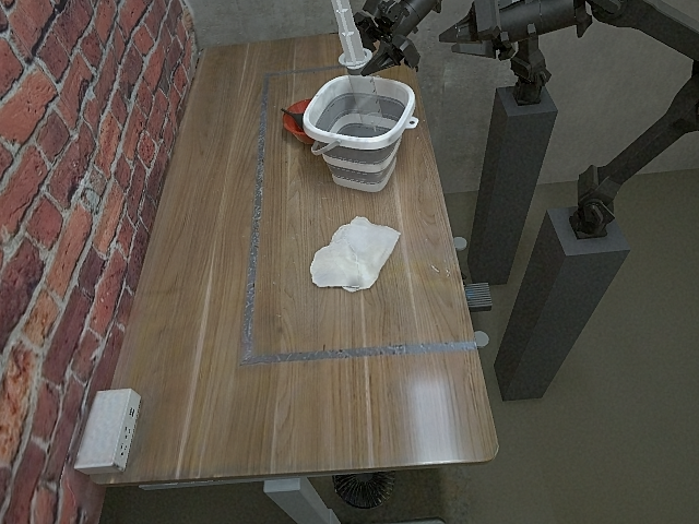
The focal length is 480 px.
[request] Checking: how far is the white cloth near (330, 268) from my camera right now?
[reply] Close to 1.07 metres.
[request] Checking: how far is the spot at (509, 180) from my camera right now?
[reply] Close to 1.56 metres.
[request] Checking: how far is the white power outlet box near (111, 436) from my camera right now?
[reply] Close to 0.85 metres.
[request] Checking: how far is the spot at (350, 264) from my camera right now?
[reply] Close to 1.07 metres.
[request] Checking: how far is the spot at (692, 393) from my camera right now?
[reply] Close to 1.70 metres.
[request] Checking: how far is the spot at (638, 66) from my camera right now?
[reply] Close to 1.89 metres.
